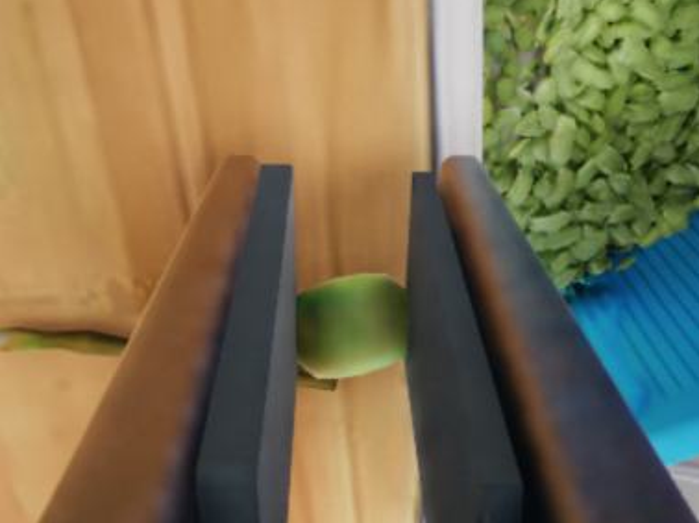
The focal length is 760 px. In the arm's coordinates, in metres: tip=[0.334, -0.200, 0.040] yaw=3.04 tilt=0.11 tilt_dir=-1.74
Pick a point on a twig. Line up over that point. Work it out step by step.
Twig: at (34, 340)
Spot straight below the gripper: (347, 221)
Error right in the picture ≈ -0.039 m
Error up in the picture ≈ -0.014 m
Picture right, in the arm's axes = (cos(yaw), sin(yaw)) = (cos(3.04), sin(3.04)) = (-0.995, 0.101)
Picture up, in the arm's axes = (-sin(yaw), cos(yaw)) = (-0.101, -0.995)
Move = error right × picture right + error up × picture up = -0.039 × (-0.995, 0.101) + (-0.014) × (-0.101, -0.995) = (0.040, 0.010) m
Goal = tip + move = (0.334, -0.200) + (0.040, 0.010) = (0.374, -0.190) m
Distance to move = √(0.040² + 0.010²) = 0.041 m
Already lined up (within 0.02 m)? 0.041 ≥ 0.02, so no
